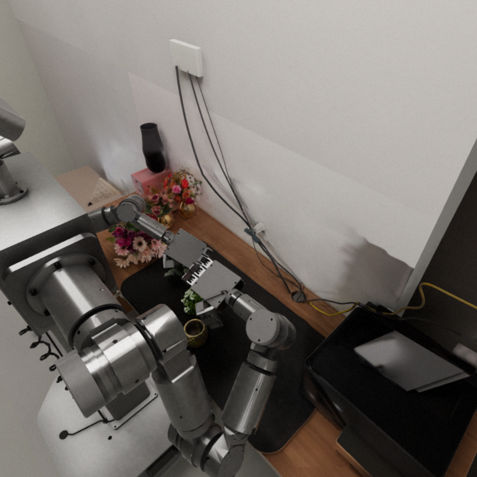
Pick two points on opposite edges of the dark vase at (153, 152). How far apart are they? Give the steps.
Physical span ≈ 22.6 cm
Opposite edges: (146, 122), (159, 172)
Span in pixels = sqrt((159 - 146)^2 + (172 - 122)^2) = 52 px
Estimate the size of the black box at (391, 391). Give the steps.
Physical span ≈ 37.2 cm
Opposite edges: (348, 461), (427, 335)
Span in pixels = sqrt((427 - 348)^2 + (461 - 335)^2) = 149 px
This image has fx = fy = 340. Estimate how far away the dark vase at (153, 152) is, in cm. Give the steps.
Distance from the camera = focal length * physical span / span in pixels = 340 * 22.6 / 52 = 147.8 cm
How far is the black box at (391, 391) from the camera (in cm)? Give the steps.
Distance from the camera = focal length * physical span / span in pixels = 340 * 37.2 / 149 = 84.9 cm
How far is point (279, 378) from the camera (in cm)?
98.4
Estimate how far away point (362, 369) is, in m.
0.845
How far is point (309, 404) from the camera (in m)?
0.932
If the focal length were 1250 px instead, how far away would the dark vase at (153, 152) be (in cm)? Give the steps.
Distance from the camera = focal length * physical span / span in pixels = 1250 * 22.6 / 52 = 543.3 cm
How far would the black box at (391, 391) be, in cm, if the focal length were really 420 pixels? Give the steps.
Distance from the camera = focal length * physical span / span in pixels = 420 * 37.2 / 149 = 104.9 cm
